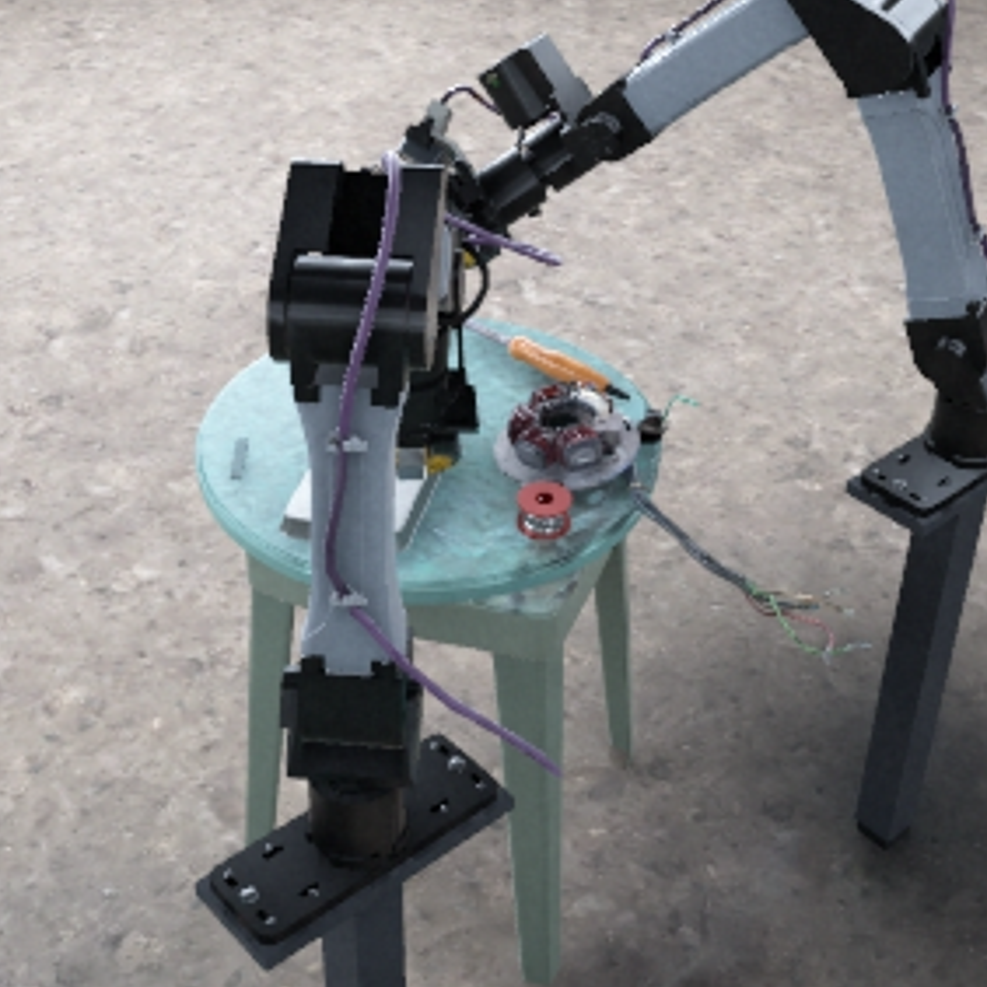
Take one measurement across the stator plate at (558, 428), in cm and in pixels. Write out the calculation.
Actual span ≈ 10.4 cm
Edge pixels: (523, 402), (603, 482)
Span in the image = √((603 − 523)² + (482 − 402)²) = 113 px
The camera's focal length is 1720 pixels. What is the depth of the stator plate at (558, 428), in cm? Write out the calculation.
Depth = focal length × actual span ÷ span in the image = 1720 × 10.4 ÷ 113 = 158.3 cm
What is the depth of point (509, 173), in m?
1.525
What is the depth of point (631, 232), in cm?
278.0
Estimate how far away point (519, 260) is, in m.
2.715
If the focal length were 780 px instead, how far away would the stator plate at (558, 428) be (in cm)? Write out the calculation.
Depth = focal length × actual span ÷ span in the image = 780 × 10.4 ÷ 113 = 71.8 cm
